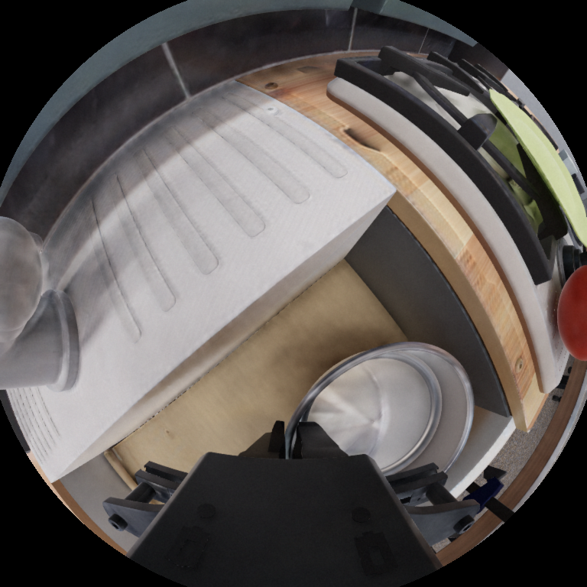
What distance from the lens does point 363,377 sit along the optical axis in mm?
103

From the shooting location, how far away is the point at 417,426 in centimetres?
9.7

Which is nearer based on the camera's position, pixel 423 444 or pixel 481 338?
pixel 481 338

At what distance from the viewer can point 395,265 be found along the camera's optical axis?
10.4 cm

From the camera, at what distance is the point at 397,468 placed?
90 mm

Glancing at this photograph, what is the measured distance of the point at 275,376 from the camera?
0.148m

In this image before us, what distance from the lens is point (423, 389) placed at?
100 mm

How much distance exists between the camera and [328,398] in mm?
102

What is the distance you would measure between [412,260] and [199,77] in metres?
0.146

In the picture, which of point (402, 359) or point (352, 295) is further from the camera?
point (352, 295)

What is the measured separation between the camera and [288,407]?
144 millimetres

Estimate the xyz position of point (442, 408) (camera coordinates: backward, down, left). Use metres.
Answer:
(-0.092, 0.068, -0.087)

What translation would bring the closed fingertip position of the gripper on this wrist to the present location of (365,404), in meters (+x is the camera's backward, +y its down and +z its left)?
(-0.019, -0.009, -0.040)

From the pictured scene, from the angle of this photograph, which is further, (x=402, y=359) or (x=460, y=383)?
(x=402, y=359)

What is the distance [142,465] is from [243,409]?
0.155 meters

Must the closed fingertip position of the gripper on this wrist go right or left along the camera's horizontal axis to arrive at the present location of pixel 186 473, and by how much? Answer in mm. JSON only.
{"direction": "left", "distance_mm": 34}

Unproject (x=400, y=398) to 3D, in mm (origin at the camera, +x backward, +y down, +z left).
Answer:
(-100, 59, -60)

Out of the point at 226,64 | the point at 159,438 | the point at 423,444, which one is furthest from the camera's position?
the point at 159,438

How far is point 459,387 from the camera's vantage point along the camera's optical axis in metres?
0.077

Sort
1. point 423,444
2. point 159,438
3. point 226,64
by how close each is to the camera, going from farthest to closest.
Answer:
point 159,438, point 423,444, point 226,64

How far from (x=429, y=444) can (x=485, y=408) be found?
0.162ft

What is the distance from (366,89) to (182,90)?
0.093 m

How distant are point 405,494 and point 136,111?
0.188 m

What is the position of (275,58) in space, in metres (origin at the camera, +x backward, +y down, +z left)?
(-0.075, -0.146, 0.011)

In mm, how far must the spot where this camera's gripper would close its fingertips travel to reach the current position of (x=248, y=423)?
76

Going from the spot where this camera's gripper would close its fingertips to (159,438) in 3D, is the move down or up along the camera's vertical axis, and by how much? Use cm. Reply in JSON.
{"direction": "down", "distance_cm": 6.7}

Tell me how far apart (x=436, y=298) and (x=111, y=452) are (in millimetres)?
322
